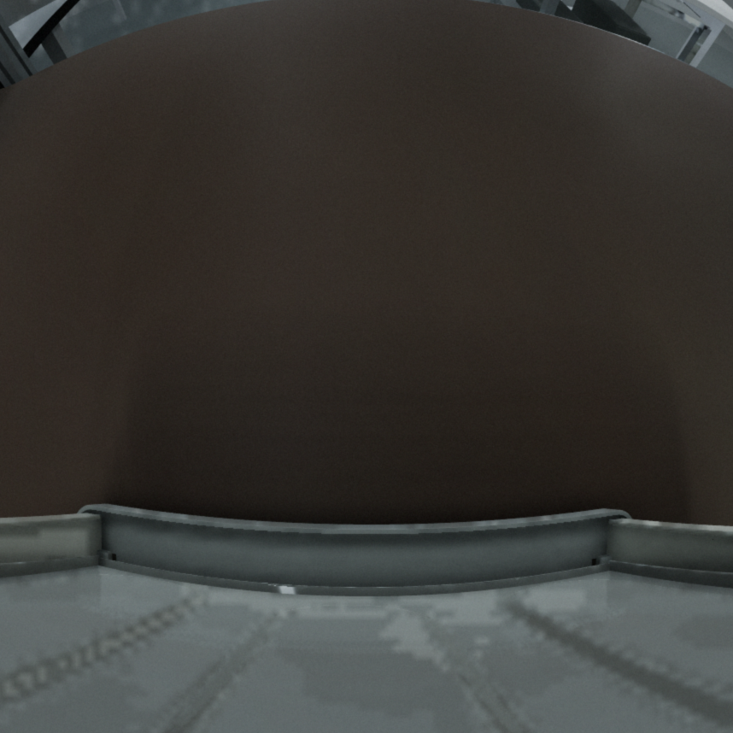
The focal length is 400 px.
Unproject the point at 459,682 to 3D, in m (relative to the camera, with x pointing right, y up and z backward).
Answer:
(0.019, -0.061, -0.060)

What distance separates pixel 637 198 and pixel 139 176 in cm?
37.0

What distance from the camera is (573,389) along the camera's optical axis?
20.0cm

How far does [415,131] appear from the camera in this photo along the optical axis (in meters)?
0.246

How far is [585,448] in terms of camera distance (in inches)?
7.52

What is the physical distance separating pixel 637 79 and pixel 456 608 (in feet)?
1.715

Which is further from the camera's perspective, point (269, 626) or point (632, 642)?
point (269, 626)

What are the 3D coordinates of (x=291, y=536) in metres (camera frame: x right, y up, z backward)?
(-0.033, -0.075, -0.164)

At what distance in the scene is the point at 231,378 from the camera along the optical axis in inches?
7.75

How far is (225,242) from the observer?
21.8 cm

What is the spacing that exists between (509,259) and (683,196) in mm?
208

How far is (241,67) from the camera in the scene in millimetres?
268

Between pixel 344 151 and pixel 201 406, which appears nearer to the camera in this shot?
pixel 201 406

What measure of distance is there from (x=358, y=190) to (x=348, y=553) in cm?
20.1

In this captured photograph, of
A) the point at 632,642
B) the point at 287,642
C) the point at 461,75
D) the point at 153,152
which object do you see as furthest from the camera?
the point at 461,75

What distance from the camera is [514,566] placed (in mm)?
161

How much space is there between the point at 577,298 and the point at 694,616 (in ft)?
0.615

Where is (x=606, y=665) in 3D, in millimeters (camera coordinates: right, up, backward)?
(51, -62, -57)

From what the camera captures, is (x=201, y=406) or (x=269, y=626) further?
(x=201, y=406)

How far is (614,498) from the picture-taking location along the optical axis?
0.603 ft

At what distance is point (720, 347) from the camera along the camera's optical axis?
21.1 cm

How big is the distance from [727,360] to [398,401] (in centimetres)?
24.8

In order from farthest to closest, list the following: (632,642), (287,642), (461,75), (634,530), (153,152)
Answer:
(461,75) > (153,152) > (634,530) > (287,642) > (632,642)
